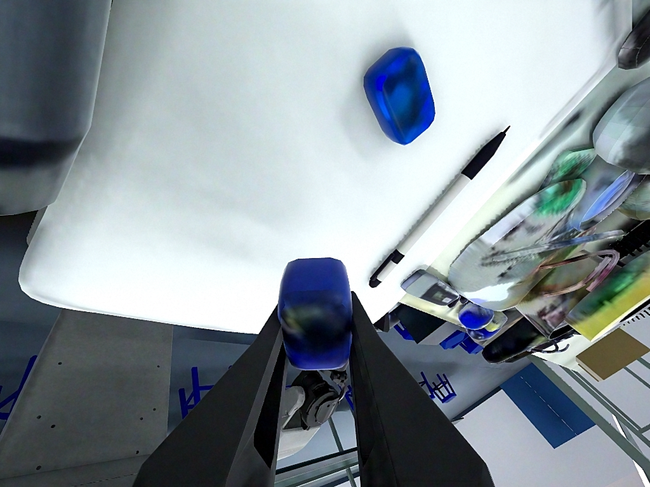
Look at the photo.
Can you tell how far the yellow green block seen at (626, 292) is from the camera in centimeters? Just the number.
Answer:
24.7
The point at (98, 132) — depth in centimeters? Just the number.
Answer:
10.2
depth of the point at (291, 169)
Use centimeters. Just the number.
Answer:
14.3
